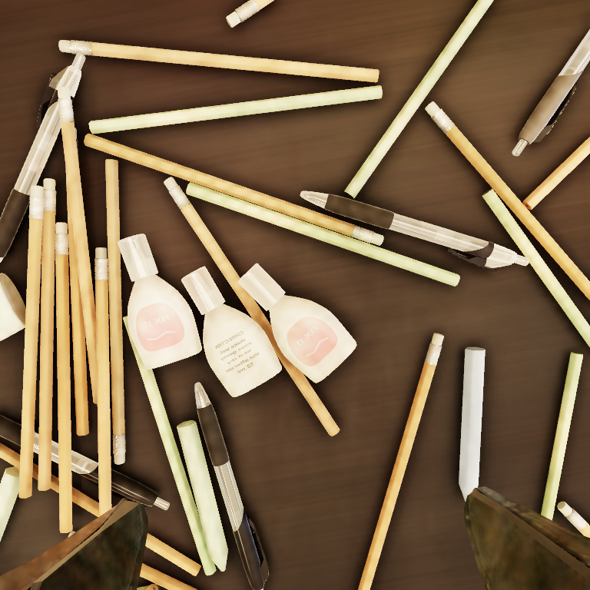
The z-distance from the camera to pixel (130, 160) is 30.4 centimeters.
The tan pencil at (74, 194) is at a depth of 29.6 centimeters.
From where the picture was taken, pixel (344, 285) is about 31.7 centimeters away.
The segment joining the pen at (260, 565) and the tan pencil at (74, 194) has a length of 25.5 centimeters.
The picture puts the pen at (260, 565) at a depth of 32.5 centimeters.
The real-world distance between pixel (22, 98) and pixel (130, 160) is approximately 7.5 centimeters.
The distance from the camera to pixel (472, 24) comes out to 29.7 centimeters.
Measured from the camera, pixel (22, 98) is 30.5 centimeters away.
